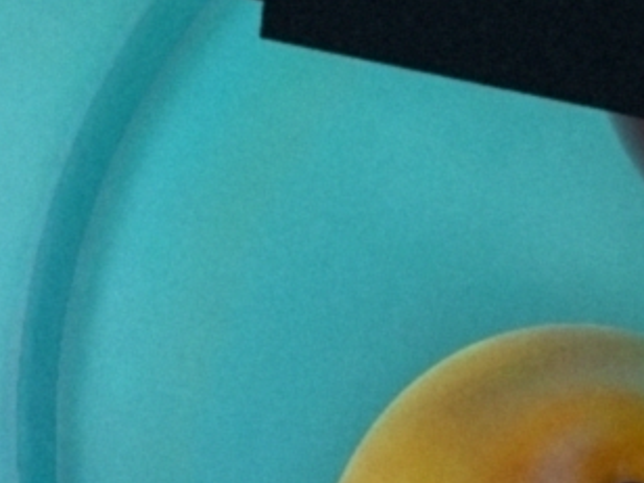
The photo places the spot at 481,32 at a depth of 30 cm.
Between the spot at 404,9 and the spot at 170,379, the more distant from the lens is the spot at 170,379.
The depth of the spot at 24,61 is 55 cm.
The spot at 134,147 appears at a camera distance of 55 cm.
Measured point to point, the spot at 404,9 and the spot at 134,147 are 26 cm apart.
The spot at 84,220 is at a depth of 55 cm.
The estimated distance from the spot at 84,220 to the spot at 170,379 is 2 cm.
